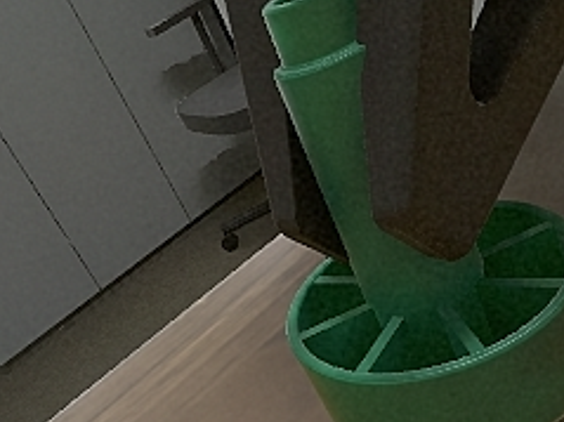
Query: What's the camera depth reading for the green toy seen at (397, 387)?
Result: Approximately 7.1 centimetres.
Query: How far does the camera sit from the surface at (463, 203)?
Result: Close to 7.4 centimetres.
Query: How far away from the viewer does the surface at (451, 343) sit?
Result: Its depth is about 7.9 centimetres.
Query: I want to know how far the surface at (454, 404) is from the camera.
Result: 7.1 centimetres from the camera.
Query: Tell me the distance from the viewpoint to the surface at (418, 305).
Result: The surface at (418, 305) sits about 7.8 centimetres away.
